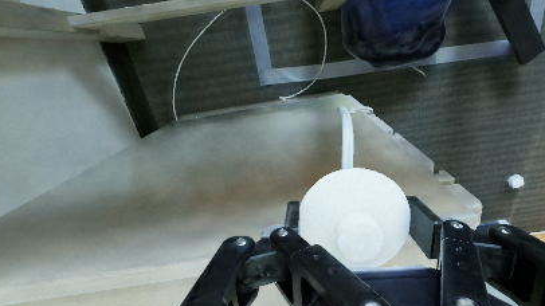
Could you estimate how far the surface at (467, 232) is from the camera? 96 millimetres
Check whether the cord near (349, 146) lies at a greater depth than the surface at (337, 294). Yes
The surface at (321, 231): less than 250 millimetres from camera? Yes
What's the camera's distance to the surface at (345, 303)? 64 millimetres
